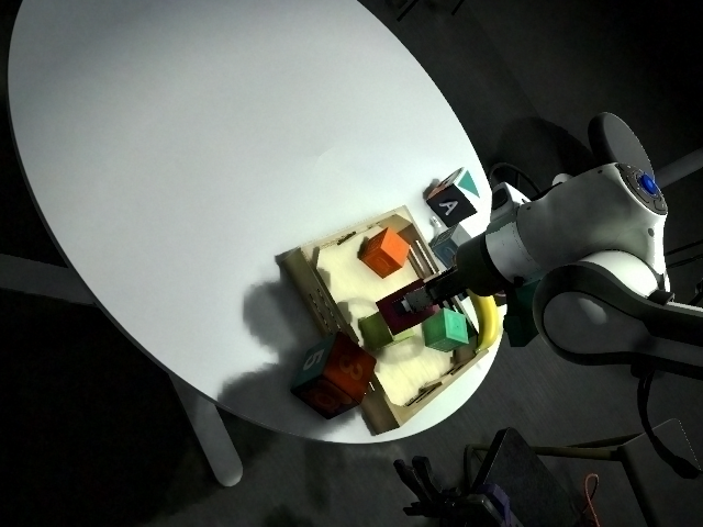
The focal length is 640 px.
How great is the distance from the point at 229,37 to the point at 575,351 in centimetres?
80.7

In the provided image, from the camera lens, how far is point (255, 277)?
0.937m

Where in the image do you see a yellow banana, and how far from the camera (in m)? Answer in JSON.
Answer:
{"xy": [490, 318], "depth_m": 1.108}

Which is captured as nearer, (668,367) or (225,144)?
(668,367)

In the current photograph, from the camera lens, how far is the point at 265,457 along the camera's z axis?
1.661 meters

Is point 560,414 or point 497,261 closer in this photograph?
point 497,261

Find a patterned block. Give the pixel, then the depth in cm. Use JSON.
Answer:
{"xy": [331, 390], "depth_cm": 85.5}

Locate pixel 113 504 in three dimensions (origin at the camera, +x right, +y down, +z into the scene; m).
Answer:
(-0.511, 0.518, 1.385)

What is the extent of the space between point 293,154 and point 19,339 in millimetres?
777

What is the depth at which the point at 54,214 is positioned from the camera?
0.782 m

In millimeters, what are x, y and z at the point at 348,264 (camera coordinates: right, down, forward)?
(-5, 1, 1066)

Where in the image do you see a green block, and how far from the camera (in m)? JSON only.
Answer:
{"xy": [446, 324], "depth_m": 1.080}

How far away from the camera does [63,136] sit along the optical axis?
832 mm

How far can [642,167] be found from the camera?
225.2 cm

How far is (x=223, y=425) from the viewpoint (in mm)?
1611

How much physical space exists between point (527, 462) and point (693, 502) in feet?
3.966

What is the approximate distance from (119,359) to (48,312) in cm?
19.0

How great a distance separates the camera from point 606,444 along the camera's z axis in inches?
90.33

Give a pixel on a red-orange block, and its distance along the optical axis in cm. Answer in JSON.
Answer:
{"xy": [375, 256], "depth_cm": 107.1}

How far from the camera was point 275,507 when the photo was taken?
1621mm

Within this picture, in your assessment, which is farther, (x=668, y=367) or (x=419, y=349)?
(x=419, y=349)

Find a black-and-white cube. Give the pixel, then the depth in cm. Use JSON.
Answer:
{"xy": [457, 204], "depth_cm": 125.2}
